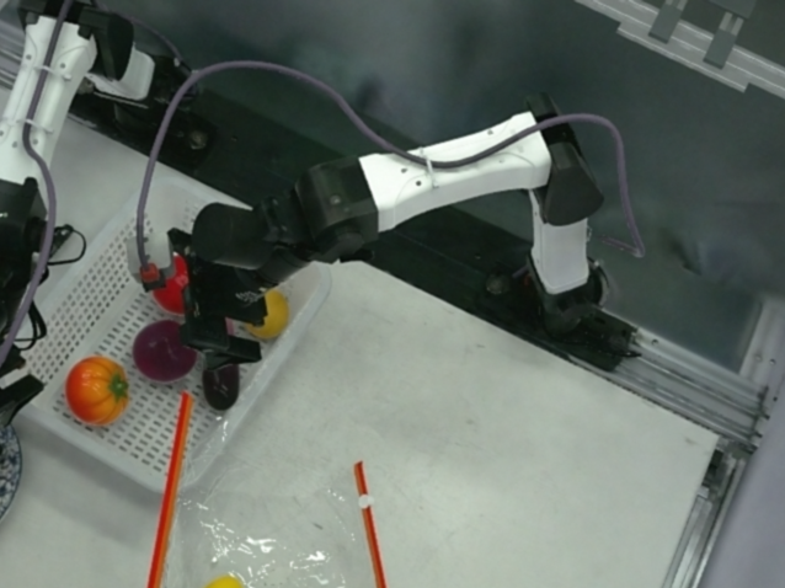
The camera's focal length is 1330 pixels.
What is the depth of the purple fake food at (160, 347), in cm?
160.4
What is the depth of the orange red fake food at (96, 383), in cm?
153.9
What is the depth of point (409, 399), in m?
1.664
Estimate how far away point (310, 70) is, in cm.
185.0
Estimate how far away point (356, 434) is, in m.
1.632
